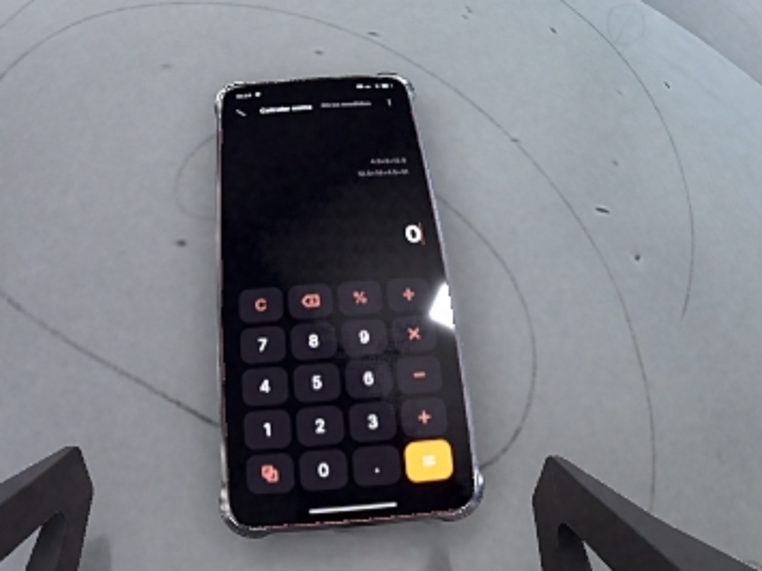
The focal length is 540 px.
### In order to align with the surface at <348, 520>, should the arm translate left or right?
Right.

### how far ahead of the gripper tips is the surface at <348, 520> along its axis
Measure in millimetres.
About 20 mm.

